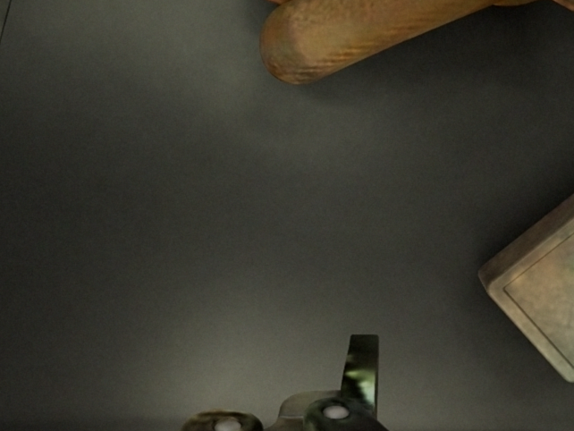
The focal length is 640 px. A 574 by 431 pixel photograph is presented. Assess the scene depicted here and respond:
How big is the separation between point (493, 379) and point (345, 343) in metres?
0.064

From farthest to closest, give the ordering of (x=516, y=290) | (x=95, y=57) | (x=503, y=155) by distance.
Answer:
1. (x=95, y=57)
2. (x=503, y=155)
3. (x=516, y=290)

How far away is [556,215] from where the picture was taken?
0.232 m

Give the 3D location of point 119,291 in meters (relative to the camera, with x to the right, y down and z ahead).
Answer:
(-0.071, 0.033, 0.281)

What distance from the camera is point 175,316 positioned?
279mm

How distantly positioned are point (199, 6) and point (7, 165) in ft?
0.346

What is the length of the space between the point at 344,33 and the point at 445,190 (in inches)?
3.08

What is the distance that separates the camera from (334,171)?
0.259 meters

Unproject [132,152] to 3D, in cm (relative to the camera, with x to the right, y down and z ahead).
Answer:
(-6.3, -2.6, 27.2)

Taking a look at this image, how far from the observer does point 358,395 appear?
122 mm

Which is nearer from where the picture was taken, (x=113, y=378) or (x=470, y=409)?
(x=470, y=409)

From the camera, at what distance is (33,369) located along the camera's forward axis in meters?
0.293

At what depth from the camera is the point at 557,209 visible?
237 millimetres

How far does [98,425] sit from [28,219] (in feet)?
0.314

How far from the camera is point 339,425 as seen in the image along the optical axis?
107 millimetres

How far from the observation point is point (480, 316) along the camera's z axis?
256 millimetres

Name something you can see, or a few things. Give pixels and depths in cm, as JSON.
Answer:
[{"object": "brown moose plush", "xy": [317, 29], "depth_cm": 21.3}]

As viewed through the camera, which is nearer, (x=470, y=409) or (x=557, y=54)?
(x=557, y=54)
